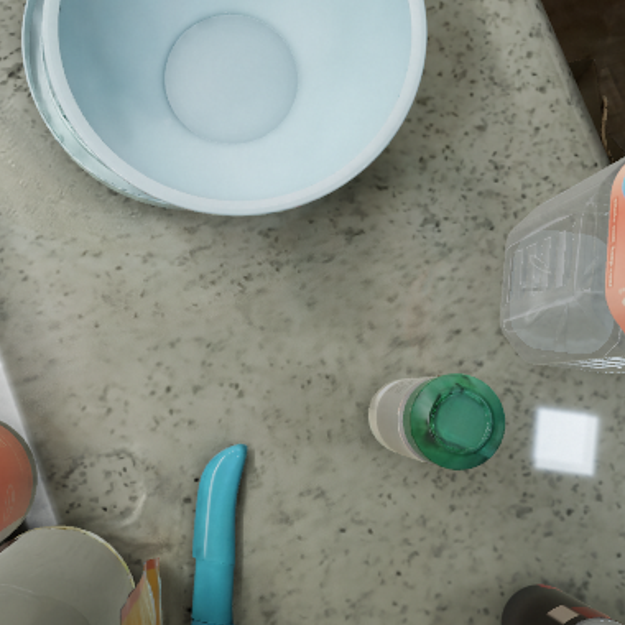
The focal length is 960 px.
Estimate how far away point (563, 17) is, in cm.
145.8
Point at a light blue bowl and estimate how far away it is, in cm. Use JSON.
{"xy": [273, 66], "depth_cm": 53.3}
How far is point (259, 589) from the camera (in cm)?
50.4
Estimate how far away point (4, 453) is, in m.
0.438
